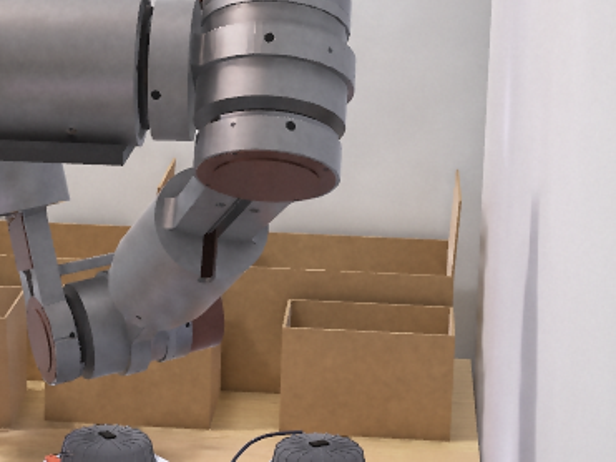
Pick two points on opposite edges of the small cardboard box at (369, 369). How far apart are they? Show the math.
Real size ≈ 15.9 cm
Edges: (280, 365), (452, 374)
Apparent size = √((452 - 280)² + (374 - 365)²) = 172 px
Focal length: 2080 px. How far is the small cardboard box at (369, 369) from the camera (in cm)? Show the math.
Distance from the camera = focal length × real size / apparent size = 2080 × 15.9 / 172 = 192.3 cm
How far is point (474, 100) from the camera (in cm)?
214.7
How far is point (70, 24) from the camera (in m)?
1.31
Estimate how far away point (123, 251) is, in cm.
150.4
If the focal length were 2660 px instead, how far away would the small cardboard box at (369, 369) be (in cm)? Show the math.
Distance from the camera = focal length × real size / apparent size = 2660 × 15.9 / 172 = 245.9 cm
